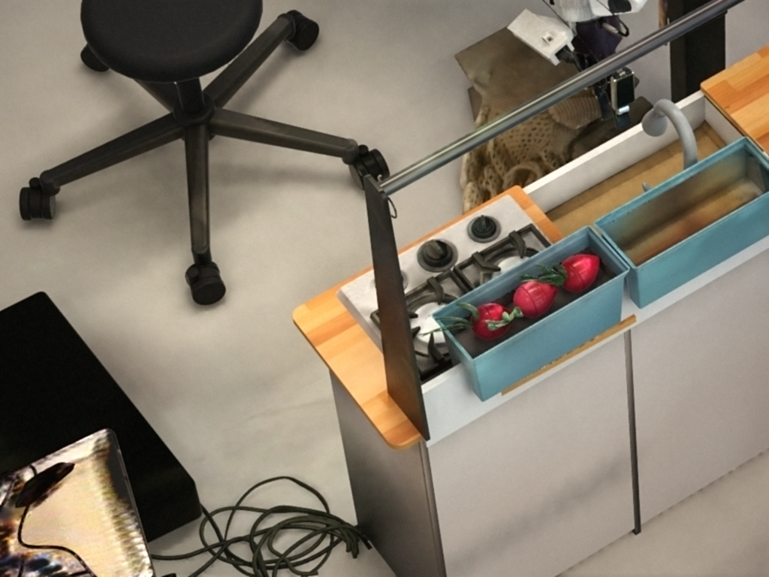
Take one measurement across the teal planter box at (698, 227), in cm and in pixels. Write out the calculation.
Physical size ≈ 14.4 cm
Edge pixels: (671, 178), (719, 263)
Size in pixels = √((719 - 671)² + (263 - 178)²) = 98 px
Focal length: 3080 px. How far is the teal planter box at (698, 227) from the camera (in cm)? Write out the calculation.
Depth = focal length · physical size / size in pixels = 3080 · 14.4 / 98 = 452.6 cm
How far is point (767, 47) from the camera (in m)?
4.61
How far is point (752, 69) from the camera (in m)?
4.58
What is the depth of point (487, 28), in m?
5.45
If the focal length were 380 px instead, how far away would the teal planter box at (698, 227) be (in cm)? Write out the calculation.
Depth = focal length · physical size / size in pixels = 380 · 14.4 / 98 = 55.8 cm
